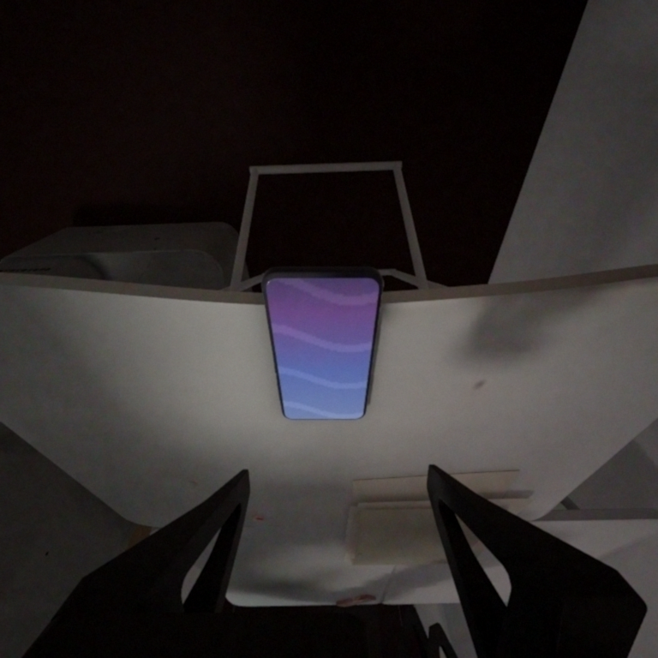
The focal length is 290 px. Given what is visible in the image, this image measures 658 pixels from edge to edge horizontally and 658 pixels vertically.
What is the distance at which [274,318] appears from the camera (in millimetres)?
176

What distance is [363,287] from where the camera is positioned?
16.3cm

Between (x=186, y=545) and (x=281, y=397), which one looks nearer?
(x=186, y=545)

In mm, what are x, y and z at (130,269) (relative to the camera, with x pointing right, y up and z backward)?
(-448, 135, -652)

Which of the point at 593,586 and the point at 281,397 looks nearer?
the point at 593,586

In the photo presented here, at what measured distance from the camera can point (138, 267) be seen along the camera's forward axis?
0.649 m

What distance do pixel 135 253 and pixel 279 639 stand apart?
2.415ft

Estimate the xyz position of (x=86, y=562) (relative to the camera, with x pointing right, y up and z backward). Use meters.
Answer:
(-0.342, -0.329, -0.406)

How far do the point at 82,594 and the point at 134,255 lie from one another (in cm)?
70.9

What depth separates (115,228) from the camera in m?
0.756

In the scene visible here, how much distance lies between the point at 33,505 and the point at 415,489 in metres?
0.487

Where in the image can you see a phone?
[308, 340]

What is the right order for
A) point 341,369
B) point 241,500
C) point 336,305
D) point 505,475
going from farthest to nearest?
point 505,475 → point 341,369 → point 336,305 → point 241,500

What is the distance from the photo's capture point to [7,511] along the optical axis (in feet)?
1.206

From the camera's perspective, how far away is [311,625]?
6.2 cm

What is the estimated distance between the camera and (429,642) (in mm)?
293

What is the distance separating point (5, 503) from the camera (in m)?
0.376
